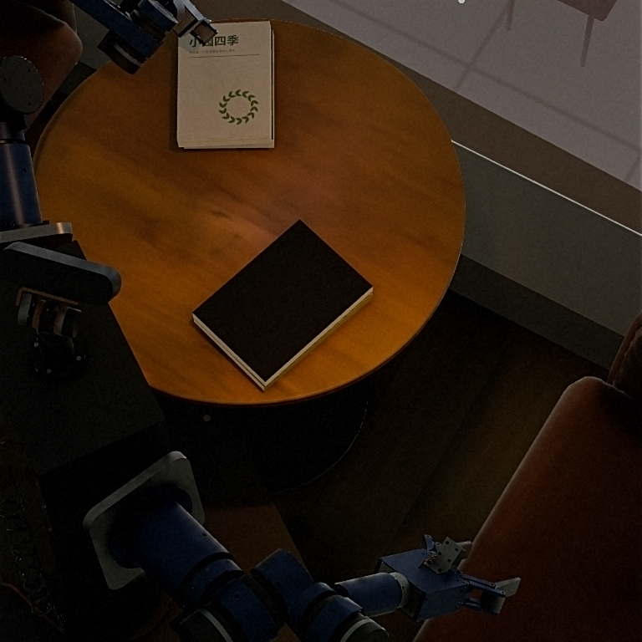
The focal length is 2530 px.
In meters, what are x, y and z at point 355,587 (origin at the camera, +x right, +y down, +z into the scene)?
(0.040, 0.308, 2.927)

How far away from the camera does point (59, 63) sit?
4.606 meters

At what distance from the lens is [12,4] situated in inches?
181.60

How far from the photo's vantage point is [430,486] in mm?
4655

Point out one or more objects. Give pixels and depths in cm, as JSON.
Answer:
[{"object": "white book", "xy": [241, 59], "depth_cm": 410.4}, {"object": "black book", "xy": [298, 277], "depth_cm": 397.2}]

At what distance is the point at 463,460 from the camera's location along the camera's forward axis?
467.7 cm

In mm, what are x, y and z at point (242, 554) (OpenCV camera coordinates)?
(-130, 387, 4190)

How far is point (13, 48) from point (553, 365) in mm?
1165

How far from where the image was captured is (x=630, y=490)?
420.7 centimetres

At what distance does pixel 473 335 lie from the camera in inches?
188.29

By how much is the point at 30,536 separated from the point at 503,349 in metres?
1.281

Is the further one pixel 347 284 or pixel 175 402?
pixel 175 402

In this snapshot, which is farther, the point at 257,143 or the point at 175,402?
the point at 175,402

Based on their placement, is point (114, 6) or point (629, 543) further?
point (629, 543)

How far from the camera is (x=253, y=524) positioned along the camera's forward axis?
4.212m

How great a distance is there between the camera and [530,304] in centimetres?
469.3

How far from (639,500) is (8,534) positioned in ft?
3.563

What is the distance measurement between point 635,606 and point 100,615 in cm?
87.0
